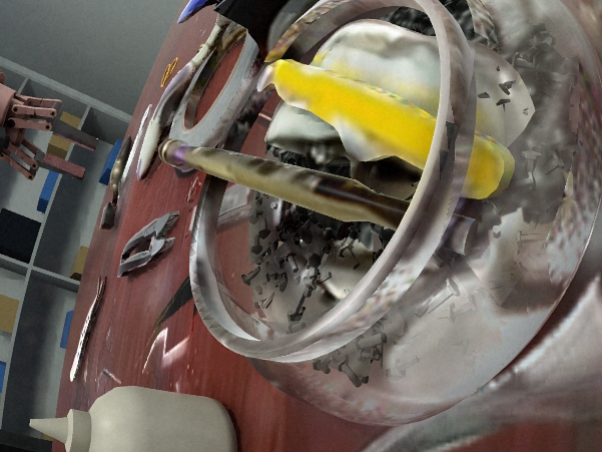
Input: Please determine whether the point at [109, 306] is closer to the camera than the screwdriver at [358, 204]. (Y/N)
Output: N.
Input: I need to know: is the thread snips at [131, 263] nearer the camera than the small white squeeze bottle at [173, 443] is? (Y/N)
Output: N.
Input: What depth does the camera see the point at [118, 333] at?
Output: 27.0 centimeters.
